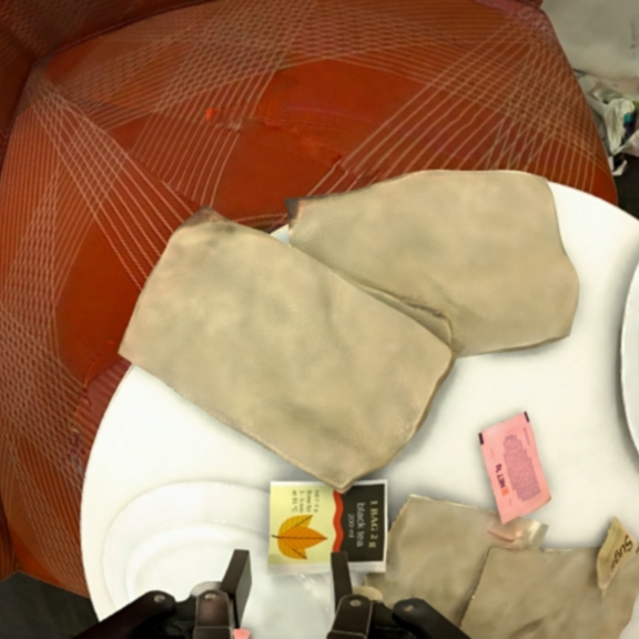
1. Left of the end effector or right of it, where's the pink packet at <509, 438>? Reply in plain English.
I'd say right.
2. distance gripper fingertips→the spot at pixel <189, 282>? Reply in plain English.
About 159 mm.
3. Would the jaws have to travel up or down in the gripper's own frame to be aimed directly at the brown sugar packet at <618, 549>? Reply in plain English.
You'd move down.
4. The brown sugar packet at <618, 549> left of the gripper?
no
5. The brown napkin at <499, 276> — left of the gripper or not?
no
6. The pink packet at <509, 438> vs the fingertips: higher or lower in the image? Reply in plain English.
The pink packet at <509, 438> is higher in the image.
